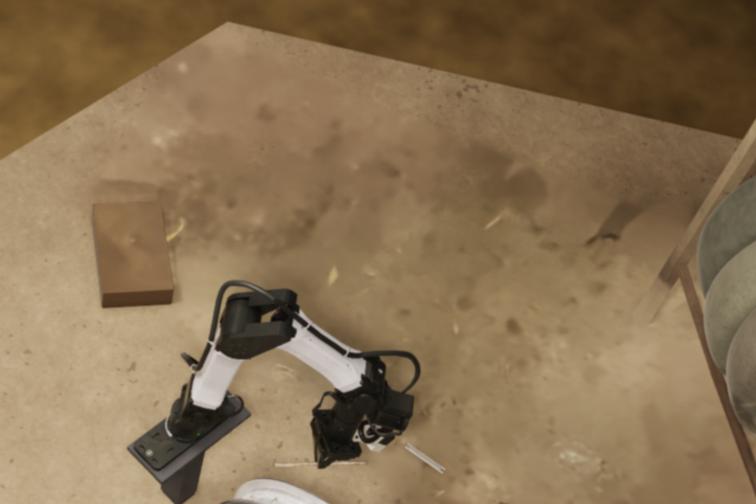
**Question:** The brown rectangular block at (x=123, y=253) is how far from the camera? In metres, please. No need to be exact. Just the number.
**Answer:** 3.2

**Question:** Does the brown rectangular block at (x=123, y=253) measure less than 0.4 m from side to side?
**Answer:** yes

